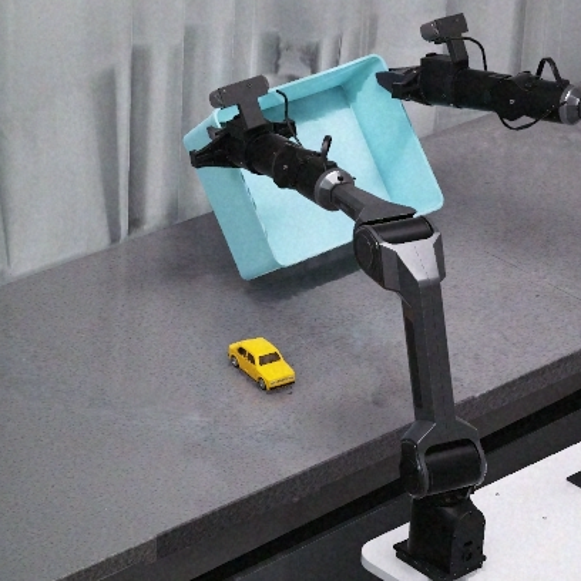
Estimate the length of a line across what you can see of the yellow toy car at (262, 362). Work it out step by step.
True size ≈ 5.0 cm
Edges: (251, 377), (275, 347)
Size in the image = √((275 - 251)² + (377 - 347)²) = 38 px
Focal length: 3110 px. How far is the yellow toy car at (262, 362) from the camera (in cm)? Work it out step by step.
Distance = focal length · true size / size in the image = 3110 · 5.0 / 38 = 409.2 cm
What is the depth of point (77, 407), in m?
4.03
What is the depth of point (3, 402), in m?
4.03
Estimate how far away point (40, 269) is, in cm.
437.7
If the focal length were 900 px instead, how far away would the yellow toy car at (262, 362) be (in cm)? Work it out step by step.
Distance = focal length · true size / size in the image = 900 · 5.0 / 38 = 118.4 cm
